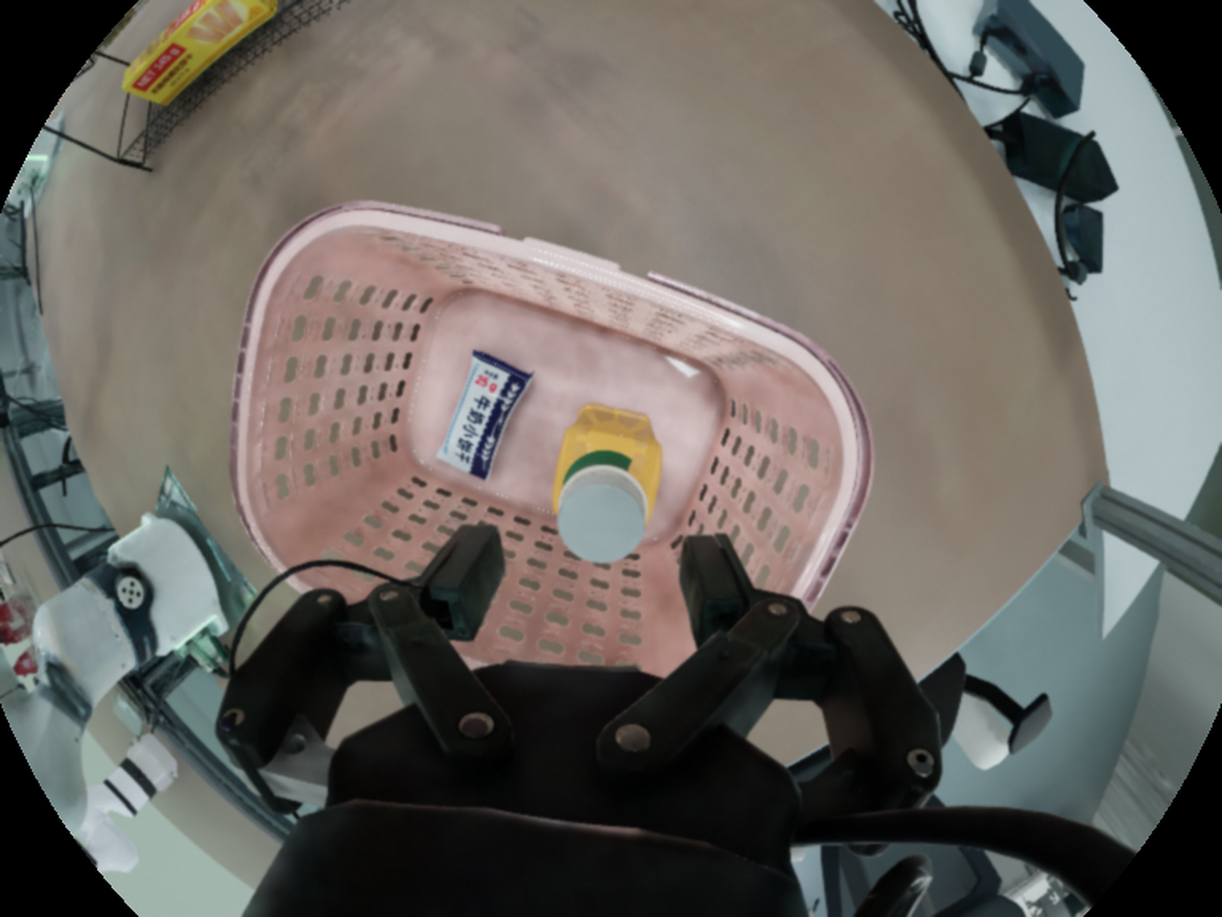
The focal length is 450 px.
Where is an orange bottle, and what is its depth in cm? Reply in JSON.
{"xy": [603, 446], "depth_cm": 23.1}
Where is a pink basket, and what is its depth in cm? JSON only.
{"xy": [600, 354], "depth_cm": 32.7}
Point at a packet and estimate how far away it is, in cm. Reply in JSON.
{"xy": [497, 395], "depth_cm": 31.5}
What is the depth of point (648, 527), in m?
0.360
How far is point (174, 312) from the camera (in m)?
0.322
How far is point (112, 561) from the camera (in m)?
0.269
